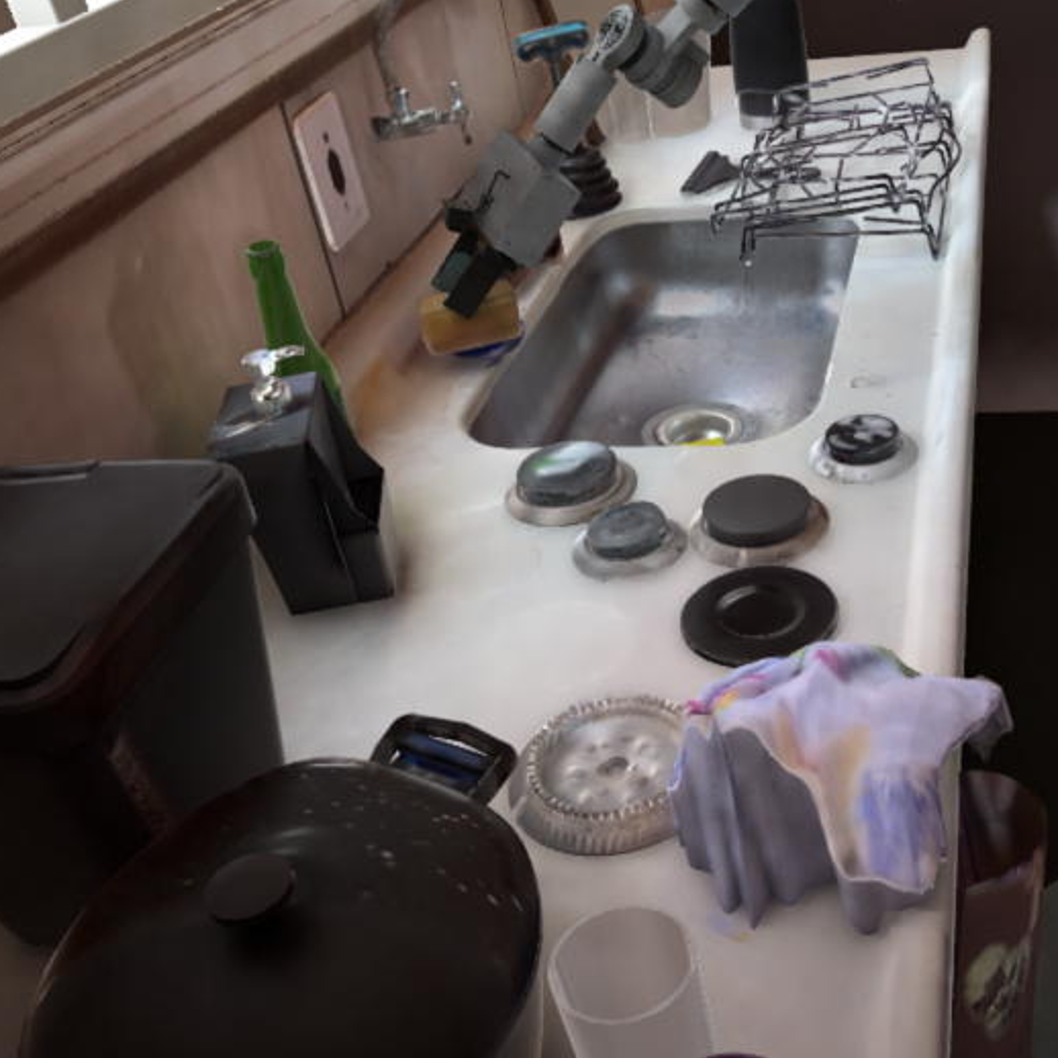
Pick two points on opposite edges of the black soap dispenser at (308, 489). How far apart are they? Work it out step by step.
True size ≈ 18.1 cm
Opposite edges: (251, 384), (370, 602)
Size in the image = √((370 - 251)² + (602 - 384)²) = 248 px
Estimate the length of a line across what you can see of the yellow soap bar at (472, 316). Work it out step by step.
True size ≈ 9.6 cm
Opposite edges: (420, 328), (518, 307)
Size in the image = √((518 - 420)² + (328 - 307)²) = 100 px
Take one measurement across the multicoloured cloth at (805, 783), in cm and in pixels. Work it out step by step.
True size ≈ 15.0 cm
Opposite edges: (680, 748), (945, 823)
Size in the image = √((945 - 680)² + (823 - 748)²) = 275 px
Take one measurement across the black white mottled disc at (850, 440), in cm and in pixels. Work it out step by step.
True size ≈ 5.9 cm
Opposite edges: (825, 440), (898, 440)
Size in the image = 898 - 825 = 73 px
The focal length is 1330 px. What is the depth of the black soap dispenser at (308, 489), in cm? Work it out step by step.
Distance from the camera = focal length · true size / size in the image = 1330 · 18.1 / 248 = 97.1 cm
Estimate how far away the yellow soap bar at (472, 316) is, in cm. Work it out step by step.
Distance from the camera = focal length · true size / size in the image = 1330 · 9.6 / 100 = 127.7 cm
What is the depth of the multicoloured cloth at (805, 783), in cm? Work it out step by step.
Distance from the camera = focal length · true size / size in the image = 1330 · 15.0 / 275 = 72.5 cm
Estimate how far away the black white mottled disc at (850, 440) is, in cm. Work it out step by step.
Distance from the camera = focal length · true size / size in the image = 1330 · 5.9 / 73 = 107.5 cm
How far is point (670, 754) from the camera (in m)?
0.822
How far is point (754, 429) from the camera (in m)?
1.449
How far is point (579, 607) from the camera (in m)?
0.970
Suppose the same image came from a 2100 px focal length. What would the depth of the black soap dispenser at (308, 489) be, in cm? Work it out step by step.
Distance from the camera = focal length · true size / size in the image = 2100 · 18.1 / 248 = 153.3 cm
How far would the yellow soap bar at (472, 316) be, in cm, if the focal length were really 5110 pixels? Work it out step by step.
Distance from the camera = focal length · true size / size in the image = 5110 · 9.6 / 100 = 490.6 cm
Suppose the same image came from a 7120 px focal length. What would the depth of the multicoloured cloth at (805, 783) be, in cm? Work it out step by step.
Distance from the camera = focal length · true size / size in the image = 7120 · 15.0 / 275 = 388.4 cm
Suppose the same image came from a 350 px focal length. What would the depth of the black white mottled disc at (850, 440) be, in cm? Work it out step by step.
Distance from the camera = focal length · true size / size in the image = 350 · 5.9 / 73 = 28.3 cm
